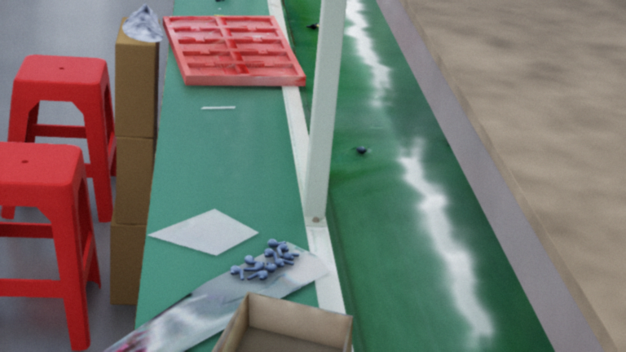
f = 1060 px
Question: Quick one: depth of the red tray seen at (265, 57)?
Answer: ~9.0 feet.

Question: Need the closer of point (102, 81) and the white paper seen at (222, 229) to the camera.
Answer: The white paper seen at (222, 229).

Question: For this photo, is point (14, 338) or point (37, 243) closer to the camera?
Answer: Point (14, 338).

